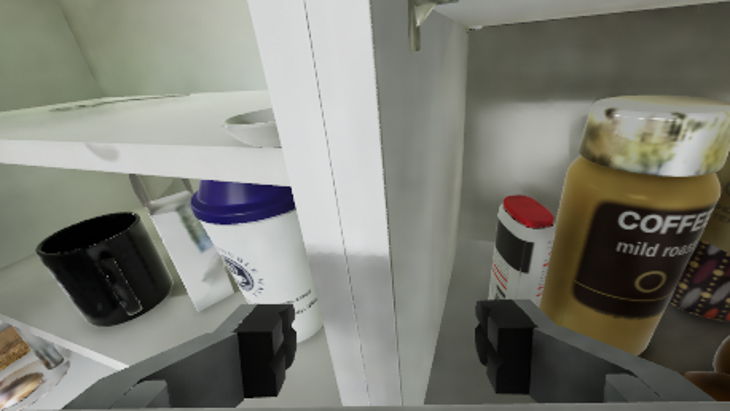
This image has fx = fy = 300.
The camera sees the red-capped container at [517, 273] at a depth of 8.4 in.
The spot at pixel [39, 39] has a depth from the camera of 18.0 in.
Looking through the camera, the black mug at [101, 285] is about 11.7 in away.
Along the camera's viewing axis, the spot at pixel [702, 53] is 8.7 in out.
